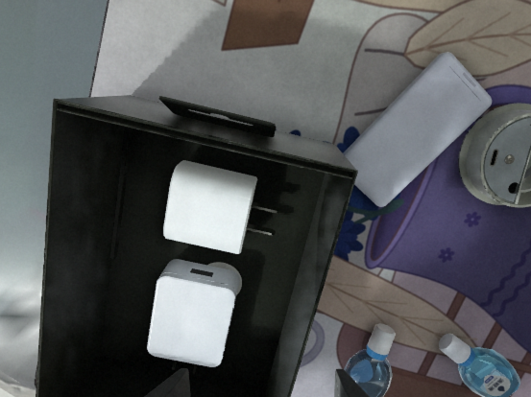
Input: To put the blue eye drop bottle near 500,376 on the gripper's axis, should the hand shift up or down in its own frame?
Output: You'd move down.
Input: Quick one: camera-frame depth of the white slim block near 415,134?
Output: 20.9 cm.
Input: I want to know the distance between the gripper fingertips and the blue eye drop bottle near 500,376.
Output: That's about 17.6 cm.
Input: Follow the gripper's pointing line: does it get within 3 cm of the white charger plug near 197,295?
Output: no
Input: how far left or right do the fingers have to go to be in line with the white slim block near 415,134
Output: Roughly 7.9 cm right.
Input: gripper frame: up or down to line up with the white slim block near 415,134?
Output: Shift up.
